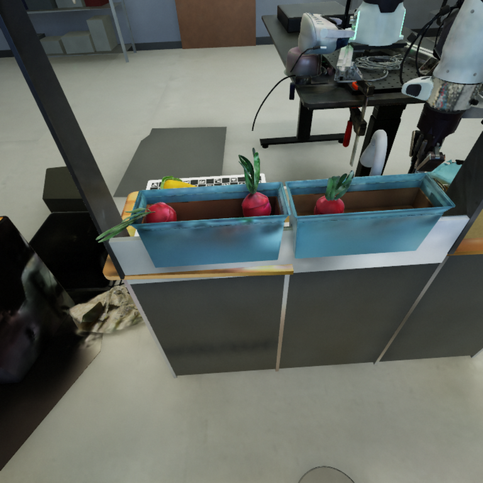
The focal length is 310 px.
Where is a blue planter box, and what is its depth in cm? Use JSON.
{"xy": [406, 200], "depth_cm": 58.4}
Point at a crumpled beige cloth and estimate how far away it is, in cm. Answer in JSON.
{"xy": [109, 305], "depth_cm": 119.4}
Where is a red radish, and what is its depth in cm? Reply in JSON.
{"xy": [158, 215], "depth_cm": 51.4}
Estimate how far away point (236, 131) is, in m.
2.29
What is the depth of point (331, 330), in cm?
85.9
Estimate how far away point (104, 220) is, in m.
0.55
